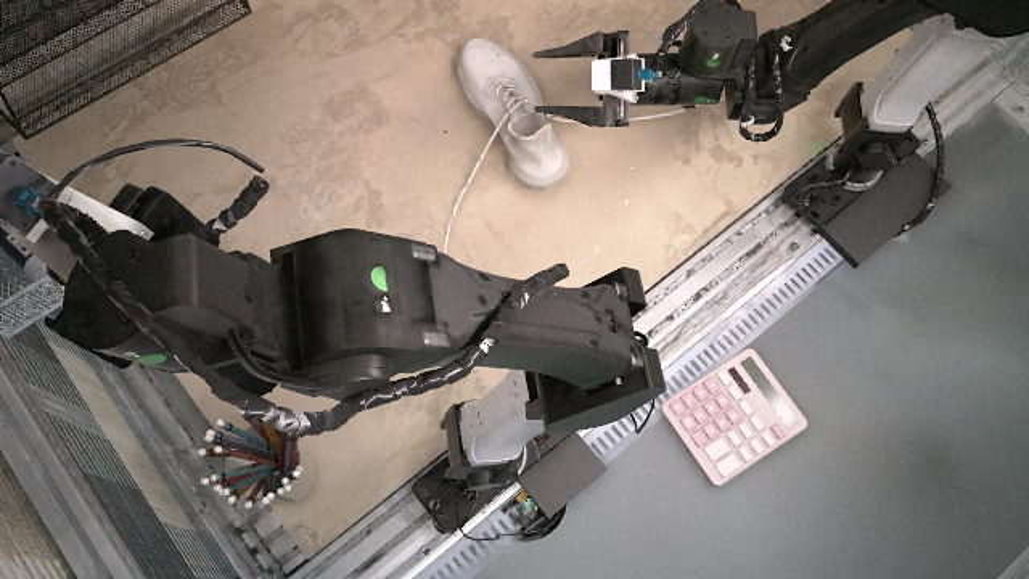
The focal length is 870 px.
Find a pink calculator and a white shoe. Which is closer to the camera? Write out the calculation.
Pink calculator: pixel (716, 431), depth ≈ 104.2 cm
White shoe: pixel (497, 87), depth ≈ 115.4 cm
Comparison: 104.2 < 115.4
Closer: pink calculator
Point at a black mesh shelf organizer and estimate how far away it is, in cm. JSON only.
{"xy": [232, 21], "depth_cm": 114.7}
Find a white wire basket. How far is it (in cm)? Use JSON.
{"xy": [5, 304], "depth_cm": 68.2}
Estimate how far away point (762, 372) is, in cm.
107.2
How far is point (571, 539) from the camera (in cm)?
101.0
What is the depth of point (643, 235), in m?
1.144
